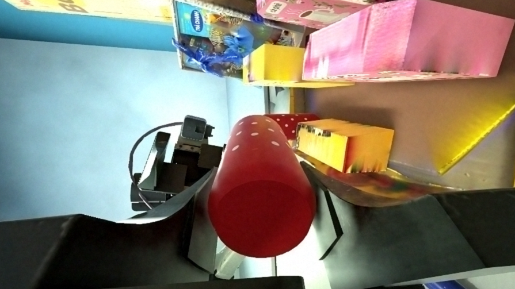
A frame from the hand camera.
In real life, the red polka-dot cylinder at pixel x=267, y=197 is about 3.3 in long.
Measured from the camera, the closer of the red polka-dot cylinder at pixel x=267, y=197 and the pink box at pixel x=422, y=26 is the red polka-dot cylinder.
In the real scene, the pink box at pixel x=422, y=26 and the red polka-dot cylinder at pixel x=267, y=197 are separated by 6.2 in, point to point.
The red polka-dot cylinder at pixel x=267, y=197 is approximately 2.1 in in width.
